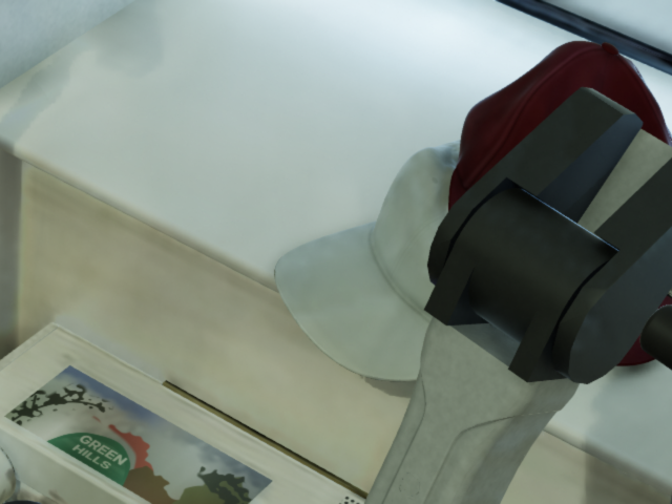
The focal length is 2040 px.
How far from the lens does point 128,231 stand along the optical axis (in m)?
1.569

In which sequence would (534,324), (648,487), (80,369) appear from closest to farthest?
(534,324) → (648,487) → (80,369)

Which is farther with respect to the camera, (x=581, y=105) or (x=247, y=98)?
(x=247, y=98)

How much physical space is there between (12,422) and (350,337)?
0.322m

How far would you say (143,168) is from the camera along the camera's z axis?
1564 millimetres

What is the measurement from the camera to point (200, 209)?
1.530 metres

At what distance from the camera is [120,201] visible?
153.4 centimetres

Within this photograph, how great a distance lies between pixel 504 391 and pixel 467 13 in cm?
86.9

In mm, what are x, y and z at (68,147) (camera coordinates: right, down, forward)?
(-206, -81, 1578)

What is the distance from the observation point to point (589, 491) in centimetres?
141.3

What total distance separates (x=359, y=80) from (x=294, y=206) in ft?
0.593

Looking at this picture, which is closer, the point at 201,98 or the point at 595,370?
the point at 595,370

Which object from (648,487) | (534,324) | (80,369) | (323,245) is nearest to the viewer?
(534,324)

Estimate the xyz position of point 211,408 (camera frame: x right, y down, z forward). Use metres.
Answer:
(-0.098, 0.124, 1.610)

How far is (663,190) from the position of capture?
94.6 cm

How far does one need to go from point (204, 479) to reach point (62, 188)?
0.253 metres

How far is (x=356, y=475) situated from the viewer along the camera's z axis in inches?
61.16

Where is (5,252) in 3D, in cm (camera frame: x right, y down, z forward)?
(-27.1, 0.0, 167.7)

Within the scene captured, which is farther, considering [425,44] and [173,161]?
[425,44]

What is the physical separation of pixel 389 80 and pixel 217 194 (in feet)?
0.702

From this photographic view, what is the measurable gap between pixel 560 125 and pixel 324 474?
0.639 m

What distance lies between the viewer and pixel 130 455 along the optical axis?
1561 millimetres

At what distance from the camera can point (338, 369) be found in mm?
1504
